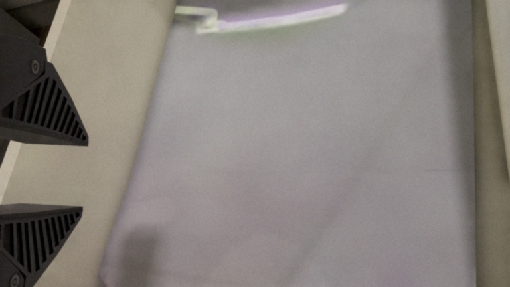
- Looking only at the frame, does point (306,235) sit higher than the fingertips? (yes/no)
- No.
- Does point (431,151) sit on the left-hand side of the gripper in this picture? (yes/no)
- No.
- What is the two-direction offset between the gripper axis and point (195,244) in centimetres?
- 4.1 centimetres right / 4.2 centimetres down.
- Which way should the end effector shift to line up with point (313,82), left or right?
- Right.
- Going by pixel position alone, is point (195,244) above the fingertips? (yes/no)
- No.
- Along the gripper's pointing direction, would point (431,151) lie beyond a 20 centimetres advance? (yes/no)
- No.
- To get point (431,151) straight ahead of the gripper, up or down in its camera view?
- Up.
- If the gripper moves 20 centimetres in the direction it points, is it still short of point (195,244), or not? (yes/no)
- No.
